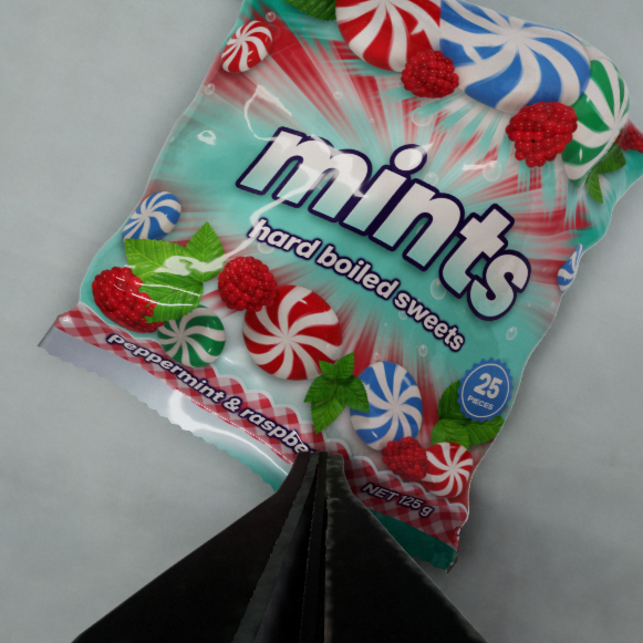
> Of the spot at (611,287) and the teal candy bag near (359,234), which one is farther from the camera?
the spot at (611,287)
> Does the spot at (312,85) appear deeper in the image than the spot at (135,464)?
no
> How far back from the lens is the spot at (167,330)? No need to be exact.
~0.12m
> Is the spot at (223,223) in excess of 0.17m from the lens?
no
